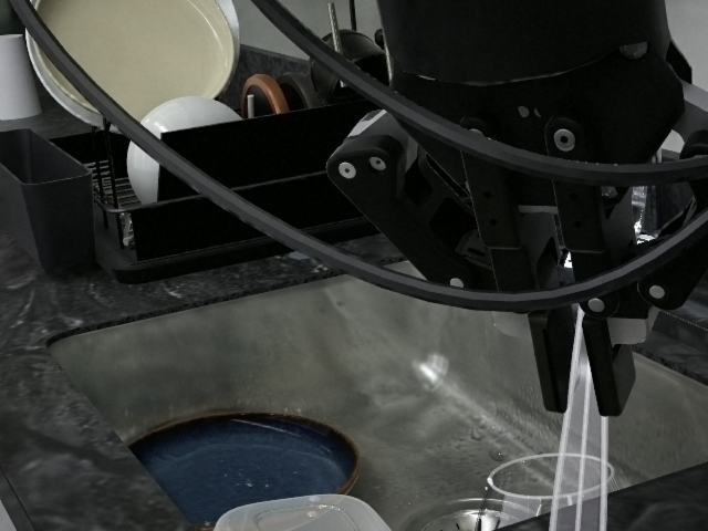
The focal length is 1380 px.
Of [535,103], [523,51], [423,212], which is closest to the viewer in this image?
[523,51]

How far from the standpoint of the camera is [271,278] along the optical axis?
51.10 inches

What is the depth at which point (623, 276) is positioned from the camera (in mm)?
353

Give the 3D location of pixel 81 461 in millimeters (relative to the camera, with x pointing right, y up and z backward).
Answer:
(-185, -133, -934)

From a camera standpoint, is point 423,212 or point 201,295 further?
point 201,295

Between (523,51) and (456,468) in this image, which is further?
(456,468)

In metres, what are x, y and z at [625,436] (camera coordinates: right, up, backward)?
(0.215, -0.135, -1.090)

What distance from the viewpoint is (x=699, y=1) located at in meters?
1.147

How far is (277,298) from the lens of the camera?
1.284 meters

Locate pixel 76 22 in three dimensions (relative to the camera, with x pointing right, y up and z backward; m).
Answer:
(-0.287, 0.251, -1.425)

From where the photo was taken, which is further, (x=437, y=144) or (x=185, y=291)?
(x=185, y=291)

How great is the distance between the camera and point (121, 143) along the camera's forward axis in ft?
5.669

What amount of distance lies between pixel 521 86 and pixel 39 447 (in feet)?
2.217

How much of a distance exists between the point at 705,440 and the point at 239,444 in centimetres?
44.3

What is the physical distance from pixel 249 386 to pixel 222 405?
0.031 metres

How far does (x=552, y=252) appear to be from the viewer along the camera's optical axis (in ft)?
1.381

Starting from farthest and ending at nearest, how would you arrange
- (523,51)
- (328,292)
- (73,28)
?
1. (73,28)
2. (328,292)
3. (523,51)

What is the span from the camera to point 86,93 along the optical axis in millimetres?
385

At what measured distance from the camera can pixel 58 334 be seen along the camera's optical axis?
3.926 feet

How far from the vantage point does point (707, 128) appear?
36.1 cm

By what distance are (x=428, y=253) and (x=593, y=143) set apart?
0.067 m

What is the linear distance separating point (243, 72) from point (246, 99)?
0.644m

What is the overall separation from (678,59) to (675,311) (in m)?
0.726
